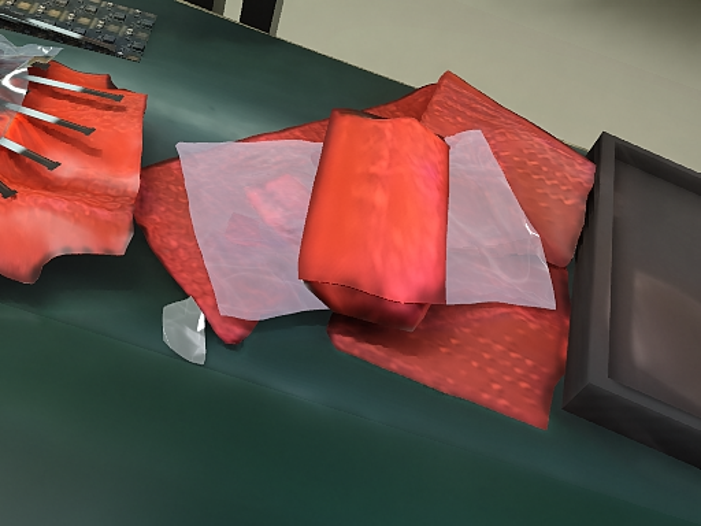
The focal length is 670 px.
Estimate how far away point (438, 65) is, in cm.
224.1
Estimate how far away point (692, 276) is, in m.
0.519
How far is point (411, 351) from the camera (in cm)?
40.9
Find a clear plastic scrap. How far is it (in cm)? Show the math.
Position in the image: (182, 332)
Edge pixels: (184, 300), (184, 358)
Size in pixels = 358 - 300 = 58 px
Real size ≈ 3.3 cm
Distance = focal length · real size / size in pixels = 670 · 3.3 / 58 = 38.1 cm
